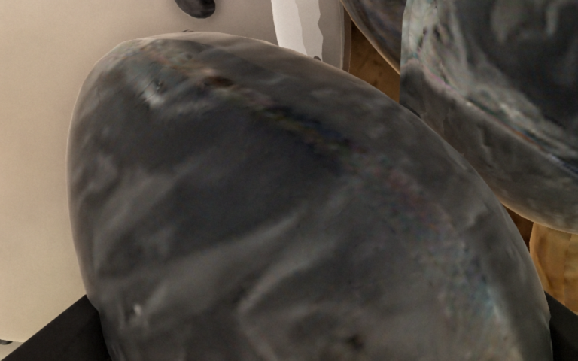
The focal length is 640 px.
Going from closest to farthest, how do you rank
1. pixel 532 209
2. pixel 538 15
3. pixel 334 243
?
pixel 334 243 → pixel 538 15 → pixel 532 209

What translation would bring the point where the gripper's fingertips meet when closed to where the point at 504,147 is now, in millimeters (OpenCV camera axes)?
(38, -28, 9)

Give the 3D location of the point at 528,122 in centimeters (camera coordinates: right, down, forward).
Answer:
(4.4, -1.1, 11.7)

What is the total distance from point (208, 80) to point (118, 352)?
0.139ft

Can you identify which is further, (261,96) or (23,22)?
(23,22)

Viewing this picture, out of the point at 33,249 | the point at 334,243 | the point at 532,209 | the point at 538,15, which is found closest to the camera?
the point at 334,243

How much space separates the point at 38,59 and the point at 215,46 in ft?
0.236

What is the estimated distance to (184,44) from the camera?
9.8cm

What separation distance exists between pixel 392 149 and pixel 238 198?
0.071 ft

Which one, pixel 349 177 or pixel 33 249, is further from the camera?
pixel 33 249

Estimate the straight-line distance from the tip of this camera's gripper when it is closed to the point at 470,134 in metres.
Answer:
0.046

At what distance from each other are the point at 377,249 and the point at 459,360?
1.7 centimetres

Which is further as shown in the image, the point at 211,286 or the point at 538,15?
the point at 538,15

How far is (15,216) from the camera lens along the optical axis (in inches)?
6.28

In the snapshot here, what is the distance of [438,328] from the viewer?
7.9cm

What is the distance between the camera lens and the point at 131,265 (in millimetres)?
88

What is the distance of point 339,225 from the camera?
0.263ft

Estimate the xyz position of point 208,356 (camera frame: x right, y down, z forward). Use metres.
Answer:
(-0.011, 0.023, 0.083)

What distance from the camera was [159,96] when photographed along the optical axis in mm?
91

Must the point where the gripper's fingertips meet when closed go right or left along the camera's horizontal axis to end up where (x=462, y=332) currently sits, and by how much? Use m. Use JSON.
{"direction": "right", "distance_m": 0.017}

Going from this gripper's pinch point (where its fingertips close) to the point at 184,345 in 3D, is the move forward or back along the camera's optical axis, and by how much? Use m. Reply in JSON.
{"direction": "back", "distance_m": 0.030}

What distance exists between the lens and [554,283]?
0.555 ft

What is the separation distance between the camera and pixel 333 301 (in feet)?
0.258

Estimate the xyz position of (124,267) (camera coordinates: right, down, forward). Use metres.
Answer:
(-0.023, 0.012, 0.089)

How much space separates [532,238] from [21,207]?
0.136m

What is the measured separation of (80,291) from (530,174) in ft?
0.368

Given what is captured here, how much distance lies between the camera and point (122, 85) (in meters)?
0.096
